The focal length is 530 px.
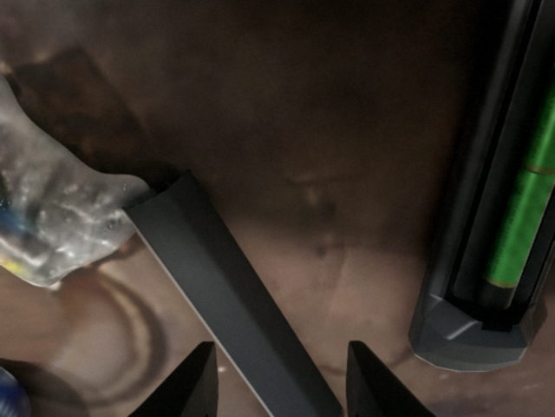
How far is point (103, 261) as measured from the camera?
237 mm

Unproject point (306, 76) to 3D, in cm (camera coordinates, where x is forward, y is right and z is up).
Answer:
(20.0, 1.1, 4.9)

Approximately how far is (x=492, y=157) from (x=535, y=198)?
0.069 ft

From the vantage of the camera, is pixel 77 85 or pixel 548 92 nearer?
pixel 548 92

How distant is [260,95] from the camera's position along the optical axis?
20.4 cm

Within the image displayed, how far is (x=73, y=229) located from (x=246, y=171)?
0.073 metres

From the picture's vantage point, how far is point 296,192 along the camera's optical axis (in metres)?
0.221

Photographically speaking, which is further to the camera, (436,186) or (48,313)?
(48,313)

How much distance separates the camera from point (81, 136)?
0.695 ft

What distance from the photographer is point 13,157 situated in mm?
201

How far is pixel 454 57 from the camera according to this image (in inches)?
7.74

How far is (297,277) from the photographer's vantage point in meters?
0.240

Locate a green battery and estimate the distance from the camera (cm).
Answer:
(499, 268), 20.8 cm

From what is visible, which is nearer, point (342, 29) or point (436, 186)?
point (342, 29)

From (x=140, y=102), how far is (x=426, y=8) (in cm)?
11.0

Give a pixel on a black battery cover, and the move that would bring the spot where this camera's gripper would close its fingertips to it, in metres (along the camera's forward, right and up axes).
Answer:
(219, 268), offset (0.107, -0.025, 0.009)

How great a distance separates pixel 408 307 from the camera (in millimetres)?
246

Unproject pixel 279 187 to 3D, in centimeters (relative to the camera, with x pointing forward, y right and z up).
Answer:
(22.0, 0.1, 0.9)
